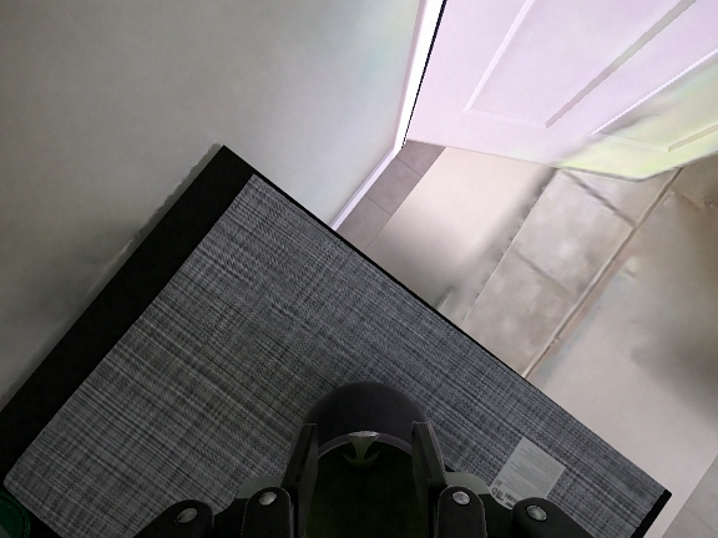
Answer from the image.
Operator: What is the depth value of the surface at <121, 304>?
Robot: 302 mm
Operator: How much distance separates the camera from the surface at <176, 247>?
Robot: 304 mm
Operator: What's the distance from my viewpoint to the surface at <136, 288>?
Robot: 302 mm
